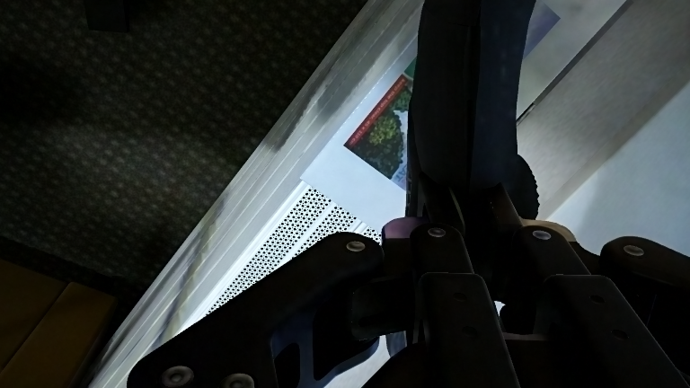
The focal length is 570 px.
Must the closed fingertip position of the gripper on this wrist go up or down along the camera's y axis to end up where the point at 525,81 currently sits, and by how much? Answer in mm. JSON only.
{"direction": "up", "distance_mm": 102}

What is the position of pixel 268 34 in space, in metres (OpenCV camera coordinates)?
(-0.146, -0.304, 1.081)

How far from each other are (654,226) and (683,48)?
126 mm

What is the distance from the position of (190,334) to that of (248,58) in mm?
1056

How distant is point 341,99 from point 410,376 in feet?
1.726

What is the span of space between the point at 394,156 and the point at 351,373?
20.2cm

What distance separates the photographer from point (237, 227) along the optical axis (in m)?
0.679

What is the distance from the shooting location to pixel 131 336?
902mm

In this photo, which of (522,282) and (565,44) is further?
(565,44)

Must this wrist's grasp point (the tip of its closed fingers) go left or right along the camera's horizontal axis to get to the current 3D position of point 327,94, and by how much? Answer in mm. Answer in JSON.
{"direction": "left", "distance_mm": 54}

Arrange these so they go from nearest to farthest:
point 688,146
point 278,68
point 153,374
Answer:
point 153,374
point 688,146
point 278,68

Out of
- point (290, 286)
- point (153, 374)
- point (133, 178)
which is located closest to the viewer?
point (153, 374)

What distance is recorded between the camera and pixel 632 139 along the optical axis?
0.355 metres

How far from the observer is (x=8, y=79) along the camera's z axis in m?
1.101

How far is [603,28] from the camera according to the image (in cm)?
49.2

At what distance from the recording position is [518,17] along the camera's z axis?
138 millimetres

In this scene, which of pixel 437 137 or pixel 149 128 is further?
pixel 149 128

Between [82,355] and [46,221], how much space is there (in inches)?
13.93

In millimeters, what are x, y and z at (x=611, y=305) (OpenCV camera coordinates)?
(44, 19, 95)

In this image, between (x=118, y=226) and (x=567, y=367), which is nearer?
(x=567, y=367)

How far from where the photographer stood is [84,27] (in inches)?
41.95

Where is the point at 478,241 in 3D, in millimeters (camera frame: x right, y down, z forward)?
(36, 13, 155)

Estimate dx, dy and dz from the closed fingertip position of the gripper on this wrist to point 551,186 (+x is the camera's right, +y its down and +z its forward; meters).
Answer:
(0.122, -0.007, 0.254)

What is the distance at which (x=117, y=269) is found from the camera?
128.4 cm

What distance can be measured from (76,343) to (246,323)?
1.086 meters

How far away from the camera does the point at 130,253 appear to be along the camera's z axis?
4.160ft

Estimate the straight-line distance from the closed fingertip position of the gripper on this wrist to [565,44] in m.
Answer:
0.386
